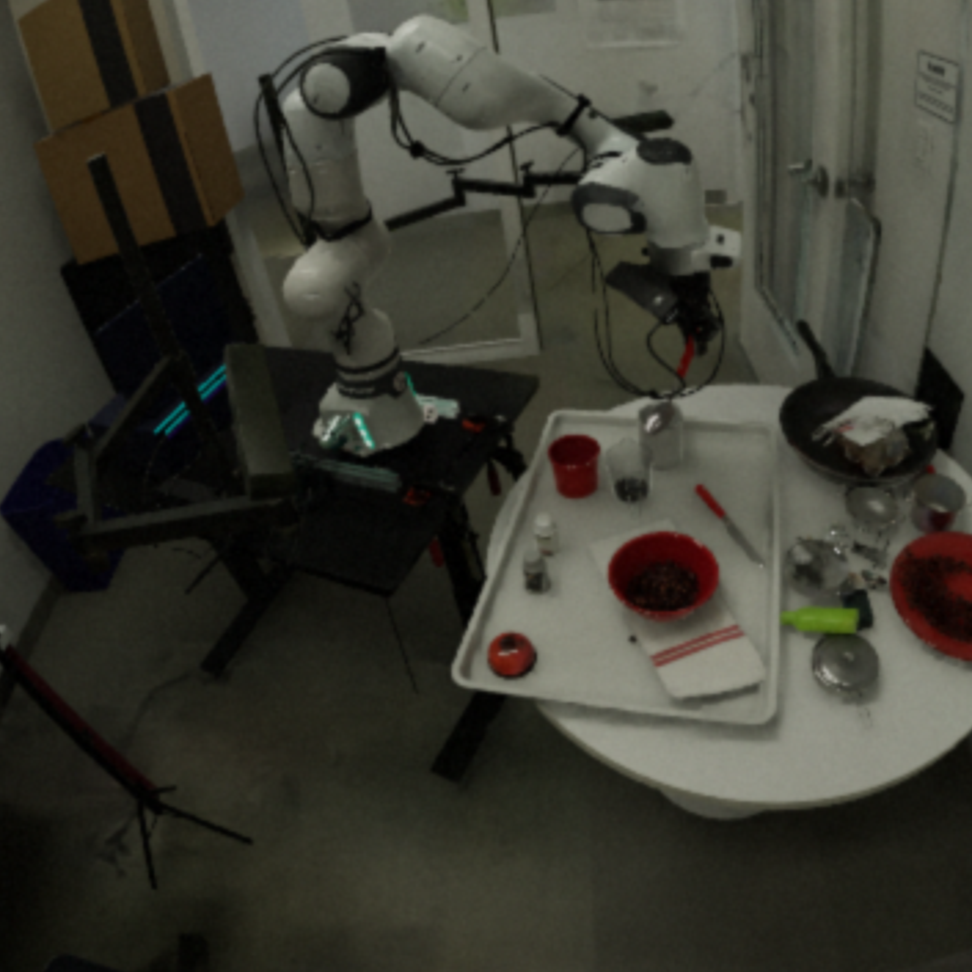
The real-world width of the red bowl at (681, 552) is close to 6 in.
In this image, the depth of the white tray at (579, 656) is roughly 39 in.
